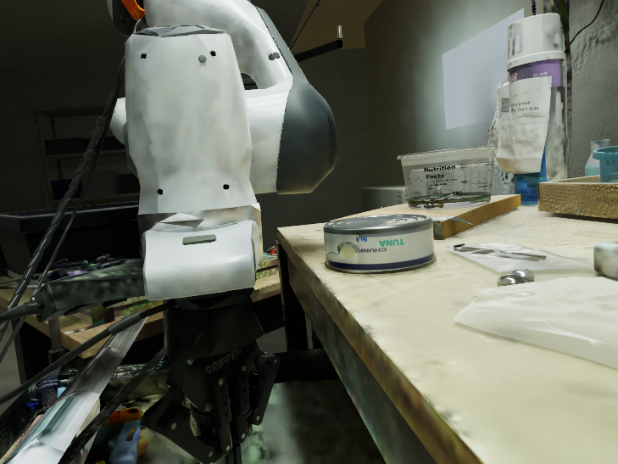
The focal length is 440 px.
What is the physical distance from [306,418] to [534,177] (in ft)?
1.454

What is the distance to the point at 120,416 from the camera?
47.5 centimetres

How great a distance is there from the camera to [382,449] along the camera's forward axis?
0.232m

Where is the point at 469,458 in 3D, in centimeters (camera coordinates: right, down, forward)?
(4.1, 5.9, 11.7)

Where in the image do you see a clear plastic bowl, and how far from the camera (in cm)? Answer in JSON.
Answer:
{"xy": [466, 171], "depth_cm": 49.2}

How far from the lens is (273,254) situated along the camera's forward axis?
1.180m

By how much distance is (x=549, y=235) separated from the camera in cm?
41.1

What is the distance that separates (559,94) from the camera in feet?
1.973

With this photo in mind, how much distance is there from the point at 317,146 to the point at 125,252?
2.977 ft

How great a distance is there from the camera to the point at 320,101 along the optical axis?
1.292 ft

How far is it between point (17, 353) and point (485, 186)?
111.4cm

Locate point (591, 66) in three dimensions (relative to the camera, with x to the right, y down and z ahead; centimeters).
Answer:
(54.0, -31.7, 86.3)

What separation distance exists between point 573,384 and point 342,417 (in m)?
0.411

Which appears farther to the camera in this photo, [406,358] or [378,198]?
[378,198]

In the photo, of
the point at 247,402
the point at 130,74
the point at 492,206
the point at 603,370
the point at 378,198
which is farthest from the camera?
the point at 378,198

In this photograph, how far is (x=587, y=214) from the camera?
47.0 centimetres

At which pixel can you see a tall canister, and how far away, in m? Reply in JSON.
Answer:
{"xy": [536, 142], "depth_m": 0.606}

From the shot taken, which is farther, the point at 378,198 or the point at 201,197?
the point at 378,198

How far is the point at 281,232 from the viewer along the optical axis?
1.939 ft

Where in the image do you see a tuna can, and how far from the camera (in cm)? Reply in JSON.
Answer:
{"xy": [347, 238], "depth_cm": 31.9}
